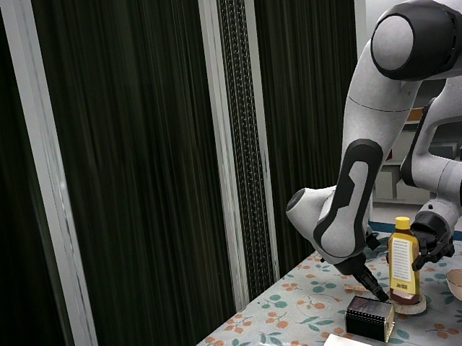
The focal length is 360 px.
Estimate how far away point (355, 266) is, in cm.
82.2
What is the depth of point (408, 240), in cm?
82.7
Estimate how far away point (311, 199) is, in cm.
78.8
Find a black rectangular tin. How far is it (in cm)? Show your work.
Pixel: (375, 319)
Endpoints: (364, 337), (374, 299)
Span in the image = sqrt((374 - 364)**2 + (337 - 299)**2) = 39 px
Actual span ~ 8.8 cm
Distance from the camera = focal length * actual span / span in the image = 360 * 8.8 / 39 = 81.2 cm
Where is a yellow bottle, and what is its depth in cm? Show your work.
Pixel: (401, 275)
Endpoints: (403, 229), (405, 304)
Span in the image = sqrt((405 - 403)**2 + (304 - 229)**2) = 75 px
Actual span ~ 18.3 cm
Distance from the camera = focal length * actual span / span in the image = 360 * 18.3 / 75 = 87.8 cm
